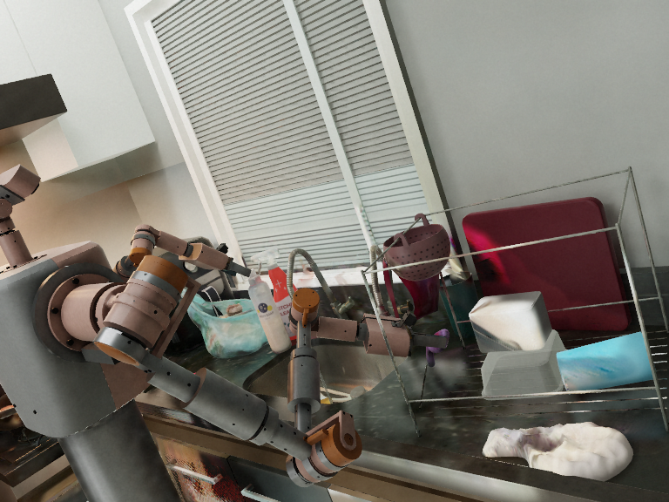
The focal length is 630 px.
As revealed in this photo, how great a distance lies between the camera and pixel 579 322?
1.355 metres

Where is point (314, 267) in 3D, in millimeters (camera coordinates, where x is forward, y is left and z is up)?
(1785, 55, -48)

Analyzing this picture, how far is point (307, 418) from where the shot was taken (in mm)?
1107

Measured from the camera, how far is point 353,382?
181.2 centimetres

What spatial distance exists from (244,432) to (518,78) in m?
0.874

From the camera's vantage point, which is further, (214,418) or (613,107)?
(613,107)

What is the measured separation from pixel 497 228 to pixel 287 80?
0.735m

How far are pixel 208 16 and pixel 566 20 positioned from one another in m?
1.071

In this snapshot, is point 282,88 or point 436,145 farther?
point 282,88

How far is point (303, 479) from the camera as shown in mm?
1028

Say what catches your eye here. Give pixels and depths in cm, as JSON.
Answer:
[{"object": "wire dish rack", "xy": [643, 329], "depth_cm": 92.6}, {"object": "white tub", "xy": [504, 331], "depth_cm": 121.5}, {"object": "dish soap bottle", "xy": [265, 302], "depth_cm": 181.1}]

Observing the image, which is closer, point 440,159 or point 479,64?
point 479,64

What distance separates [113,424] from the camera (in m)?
1.195

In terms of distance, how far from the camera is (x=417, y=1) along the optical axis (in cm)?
136.9

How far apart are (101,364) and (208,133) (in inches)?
43.85

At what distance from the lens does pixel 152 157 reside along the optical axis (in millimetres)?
2328

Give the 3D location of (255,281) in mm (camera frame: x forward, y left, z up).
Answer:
(1809, 225, -88)

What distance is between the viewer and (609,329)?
1.314 metres
